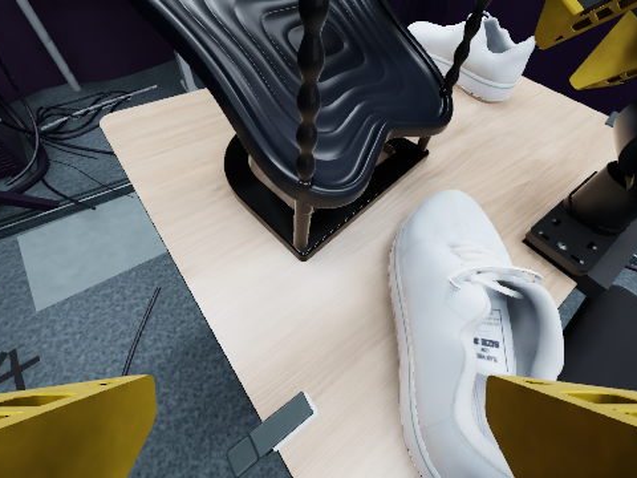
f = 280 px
(1) depth of pixel (400, 272)
Use a full sentence.
Solution: The camera is separated from pixel (400, 272) by 272 millimeters.
(2) depth of pixel (143, 165)
Use a full sentence.
Solution: The camera is separated from pixel (143, 165) by 385 millimeters.
(3) depth of the shoe rack at (308, 89)
Use a full sentence.
Solution: The camera is separated from the shoe rack at (308, 89) by 170 millimeters.
(4) depth of pixel (439, 352)
Use a full sentence.
Solution: The camera is separated from pixel (439, 352) by 189 millimeters.
(5) depth of pixel (19, 122)
Use a full sentence.
Solution: The camera is separated from pixel (19, 122) by 1213 millimeters.
(6) depth of pixel (417, 189)
Use a full sentence.
Solution: The camera is separated from pixel (417, 189) by 391 millimeters.
